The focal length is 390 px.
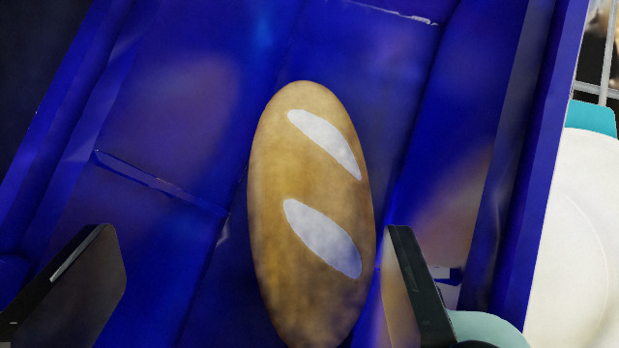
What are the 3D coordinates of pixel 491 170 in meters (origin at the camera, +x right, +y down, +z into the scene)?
(0.050, -0.001, 0.108)

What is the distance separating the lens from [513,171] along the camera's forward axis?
0.107m

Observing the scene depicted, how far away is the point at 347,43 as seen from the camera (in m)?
0.250

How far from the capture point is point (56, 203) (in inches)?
4.27

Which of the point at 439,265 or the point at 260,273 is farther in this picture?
the point at 260,273

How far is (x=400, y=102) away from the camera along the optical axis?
0.241 metres

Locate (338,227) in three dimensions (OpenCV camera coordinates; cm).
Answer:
(1.3, 2.5, 18.0)

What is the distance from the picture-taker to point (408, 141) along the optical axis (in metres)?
0.234

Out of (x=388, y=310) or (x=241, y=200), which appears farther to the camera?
(x=241, y=200)

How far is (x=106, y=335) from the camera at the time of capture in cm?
14.7

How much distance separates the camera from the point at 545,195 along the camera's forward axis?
0.317 feet

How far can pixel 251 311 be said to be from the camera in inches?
8.56

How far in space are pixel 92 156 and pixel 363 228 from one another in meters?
0.120

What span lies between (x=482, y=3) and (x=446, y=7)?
2.67 inches

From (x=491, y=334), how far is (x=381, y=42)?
21.5 centimetres

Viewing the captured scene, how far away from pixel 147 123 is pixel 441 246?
10.6 centimetres

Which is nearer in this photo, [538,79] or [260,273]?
[538,79]
